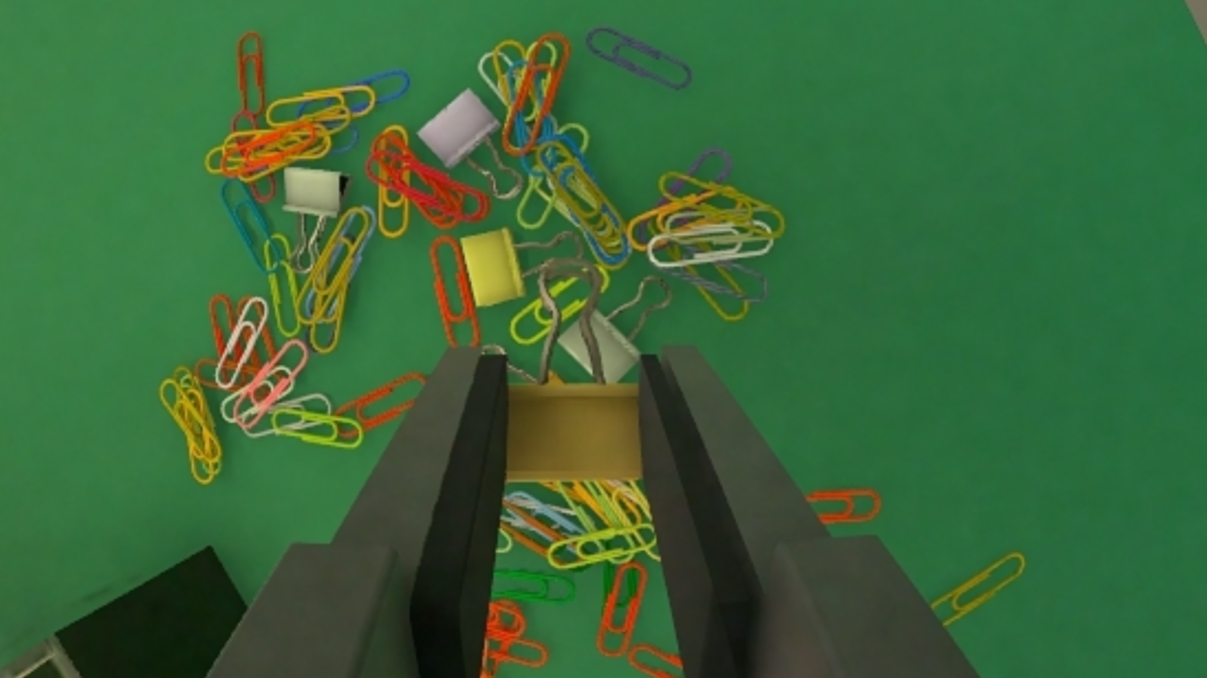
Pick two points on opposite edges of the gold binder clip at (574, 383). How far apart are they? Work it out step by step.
True size ≈ 2.7 cm
Edge pixels: (574, 257), (574, 481)
Size in the image = 481 − 257 = 224 px
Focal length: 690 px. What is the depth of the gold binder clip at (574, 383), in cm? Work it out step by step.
Depth = focal length × true size ÷ size in the image = 690 × 2.7 ÷ 224 = 8.3 cm
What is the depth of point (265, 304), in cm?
17.3
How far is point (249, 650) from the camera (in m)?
0.029
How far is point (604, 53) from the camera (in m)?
0.152
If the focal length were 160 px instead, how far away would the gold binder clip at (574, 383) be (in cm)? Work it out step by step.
Depth = focal length × true size ÷ size in the image = 160 × 2.7 ÷ 224 = 1.9 cm
